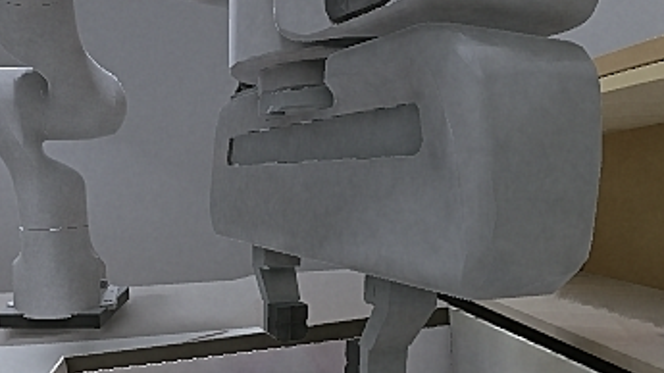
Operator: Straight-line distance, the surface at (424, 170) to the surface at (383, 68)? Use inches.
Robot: 1.2
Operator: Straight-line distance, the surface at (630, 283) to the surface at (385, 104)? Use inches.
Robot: 35.1
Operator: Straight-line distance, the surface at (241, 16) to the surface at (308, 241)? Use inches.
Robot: 3.5
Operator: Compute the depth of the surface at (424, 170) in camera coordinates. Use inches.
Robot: 6.6
